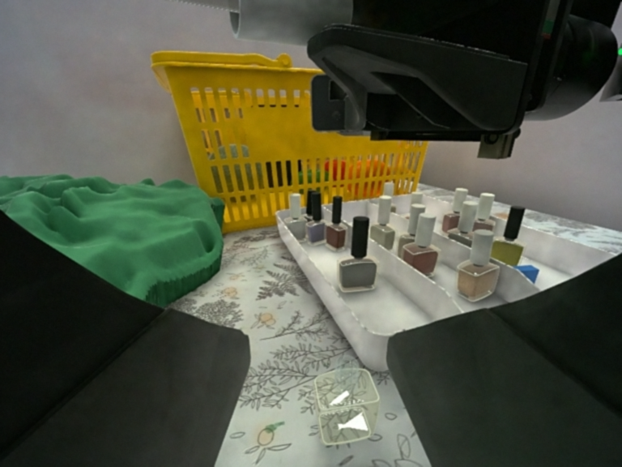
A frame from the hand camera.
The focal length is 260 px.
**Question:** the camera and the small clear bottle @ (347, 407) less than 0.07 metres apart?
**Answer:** no

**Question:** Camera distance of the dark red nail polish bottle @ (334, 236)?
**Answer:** 0.323 metres

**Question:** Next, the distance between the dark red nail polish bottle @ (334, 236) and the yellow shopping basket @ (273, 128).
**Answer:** 0.177 metres

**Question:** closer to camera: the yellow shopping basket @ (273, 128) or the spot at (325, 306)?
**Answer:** the spot at (325, 306)

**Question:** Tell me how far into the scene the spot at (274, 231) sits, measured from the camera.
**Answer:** 0.407 metres

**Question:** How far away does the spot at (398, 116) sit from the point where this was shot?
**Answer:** 0.138 metres

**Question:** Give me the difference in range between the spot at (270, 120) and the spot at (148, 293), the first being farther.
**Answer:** 0.141 metres

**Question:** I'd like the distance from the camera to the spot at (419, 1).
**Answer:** 0.082 metres

